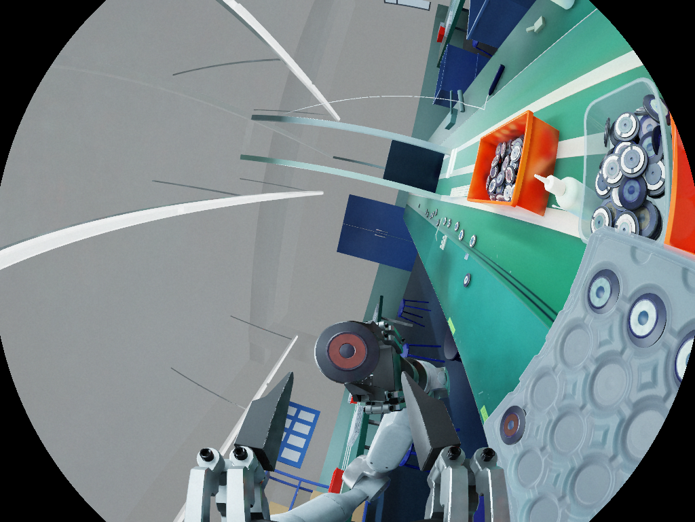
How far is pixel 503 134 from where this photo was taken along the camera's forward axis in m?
0.51

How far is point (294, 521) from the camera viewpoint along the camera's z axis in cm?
24.2

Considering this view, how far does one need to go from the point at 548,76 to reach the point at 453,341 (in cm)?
145.4

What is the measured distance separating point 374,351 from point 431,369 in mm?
219

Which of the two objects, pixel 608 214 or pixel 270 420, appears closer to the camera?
pixel 270 420

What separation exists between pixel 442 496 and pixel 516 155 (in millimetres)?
641

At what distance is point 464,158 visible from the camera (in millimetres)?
1100

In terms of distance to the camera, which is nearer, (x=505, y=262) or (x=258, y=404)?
(x=258, y=404)

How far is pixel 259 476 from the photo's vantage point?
64 mm

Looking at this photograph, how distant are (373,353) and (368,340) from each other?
0.01 meters

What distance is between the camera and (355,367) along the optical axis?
0.17 meters

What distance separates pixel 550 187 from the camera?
257 mm

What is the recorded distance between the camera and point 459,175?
115.9cm

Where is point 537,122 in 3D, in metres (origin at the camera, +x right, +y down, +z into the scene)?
(0.399, -0.291, 0.344)

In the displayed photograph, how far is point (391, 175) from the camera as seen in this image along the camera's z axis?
176.2 cm

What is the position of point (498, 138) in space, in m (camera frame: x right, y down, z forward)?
(0.446, -0.360, 0.565)

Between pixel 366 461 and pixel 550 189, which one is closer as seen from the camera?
pixel 550 189
